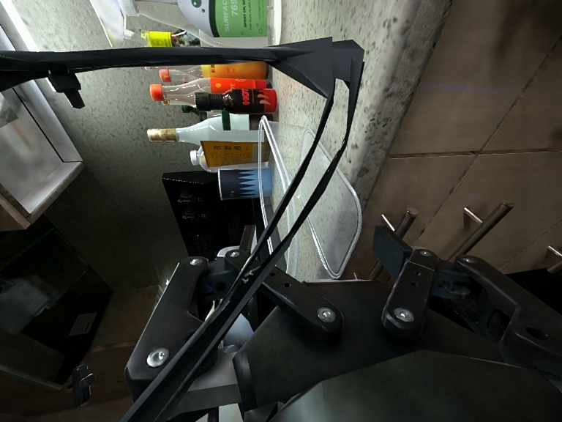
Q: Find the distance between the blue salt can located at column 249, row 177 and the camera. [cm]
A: 57.1 cm
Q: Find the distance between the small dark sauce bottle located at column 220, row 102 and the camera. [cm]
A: 41.6 cm
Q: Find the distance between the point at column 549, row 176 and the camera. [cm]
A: 28.0 cm
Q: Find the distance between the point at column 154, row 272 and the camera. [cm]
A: 114.5 cm
